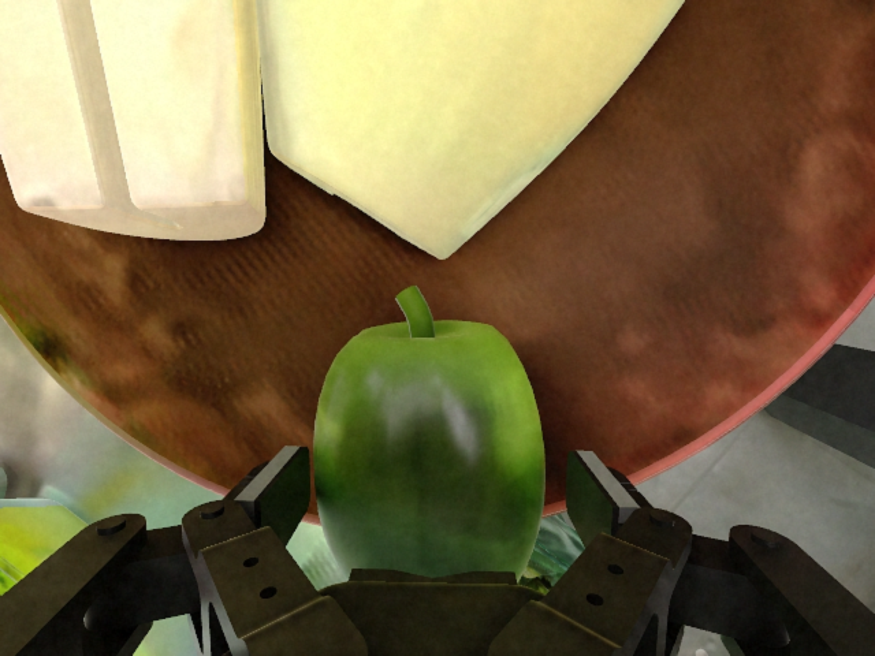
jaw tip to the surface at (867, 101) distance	21.2 cm
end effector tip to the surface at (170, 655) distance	26.0 cm
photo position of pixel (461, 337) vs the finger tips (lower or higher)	higher
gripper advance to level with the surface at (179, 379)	6.8 cm
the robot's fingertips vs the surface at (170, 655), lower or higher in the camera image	higher
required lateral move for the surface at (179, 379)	left
